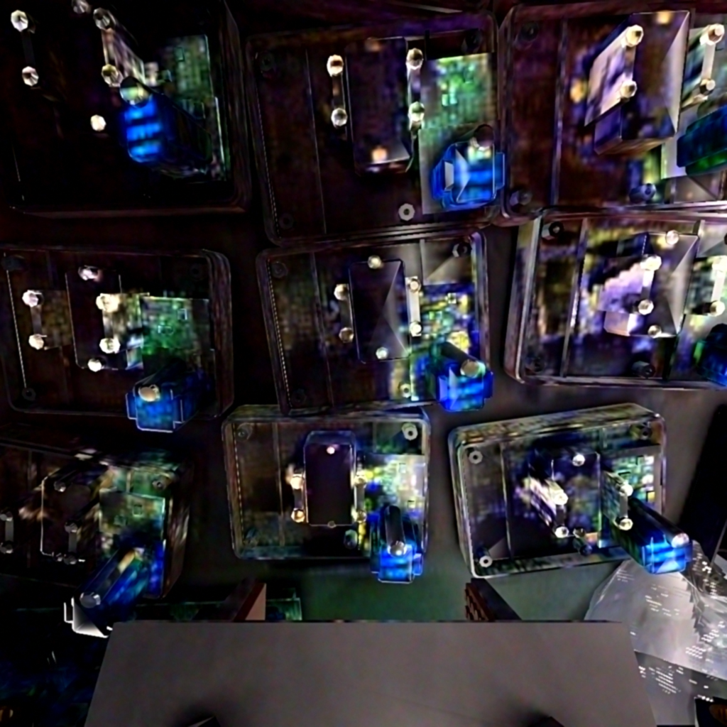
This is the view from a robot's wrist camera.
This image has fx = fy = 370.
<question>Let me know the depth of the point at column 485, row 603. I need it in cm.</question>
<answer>10.5</answer>
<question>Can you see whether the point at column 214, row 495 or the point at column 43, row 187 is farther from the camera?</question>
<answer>point at column 214, row 495</answer>
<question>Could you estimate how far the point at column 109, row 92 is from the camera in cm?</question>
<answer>13.0</answer>
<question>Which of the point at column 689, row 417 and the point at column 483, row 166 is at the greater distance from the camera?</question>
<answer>point at column 689, row 417</answer>
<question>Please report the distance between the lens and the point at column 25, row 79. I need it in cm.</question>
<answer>11.9</answer>
